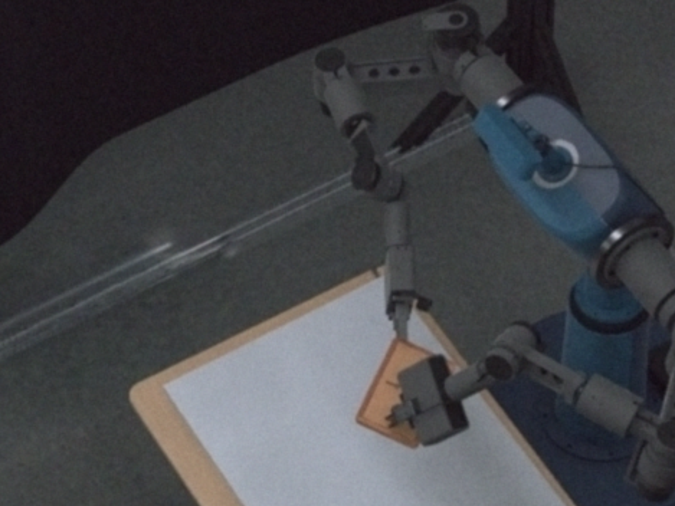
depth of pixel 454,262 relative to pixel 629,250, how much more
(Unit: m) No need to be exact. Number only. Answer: 1.4
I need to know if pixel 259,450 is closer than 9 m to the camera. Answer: Yes.
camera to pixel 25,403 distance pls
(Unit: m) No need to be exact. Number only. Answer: 5.5
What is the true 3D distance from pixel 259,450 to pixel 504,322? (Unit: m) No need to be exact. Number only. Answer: 1.1
